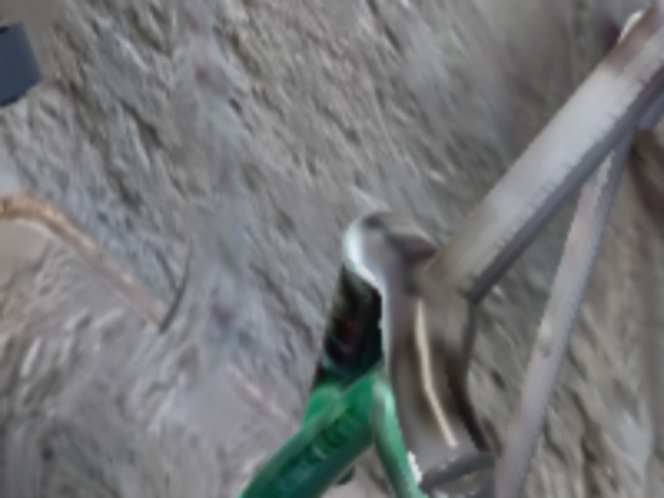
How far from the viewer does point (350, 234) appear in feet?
6.04

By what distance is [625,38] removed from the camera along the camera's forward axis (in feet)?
5.61

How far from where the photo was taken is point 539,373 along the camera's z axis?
1.84 m

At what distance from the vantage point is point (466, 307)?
5.802 feet

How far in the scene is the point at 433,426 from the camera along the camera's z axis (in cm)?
172.2

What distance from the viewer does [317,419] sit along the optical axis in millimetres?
1872

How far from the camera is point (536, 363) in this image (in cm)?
184.2
